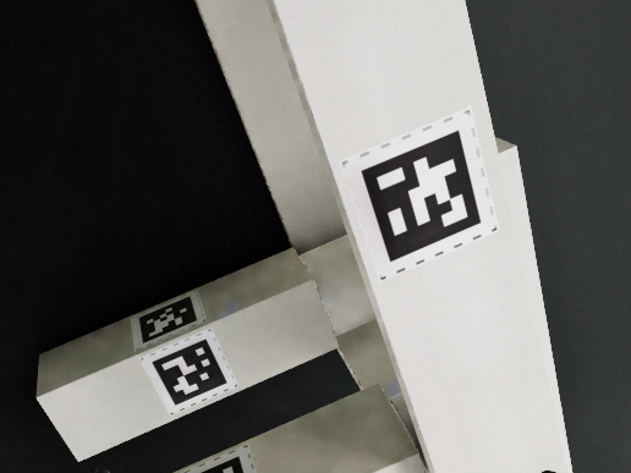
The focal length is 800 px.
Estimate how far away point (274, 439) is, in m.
0.209
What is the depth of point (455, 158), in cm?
14.9
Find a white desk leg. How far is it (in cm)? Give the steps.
Pixel: (243, 328)
Edges: (46, 413), (320, 296)
Span in pixels = √((320 − 46)² + (413 − 296)²) = 298 px
Physical span ≈ 10.0 cm
Depth = focal length × physical span ÷ span in pixels = 800 × 10.0 ÷ 298 = 26.8 cm
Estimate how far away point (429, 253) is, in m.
0.156
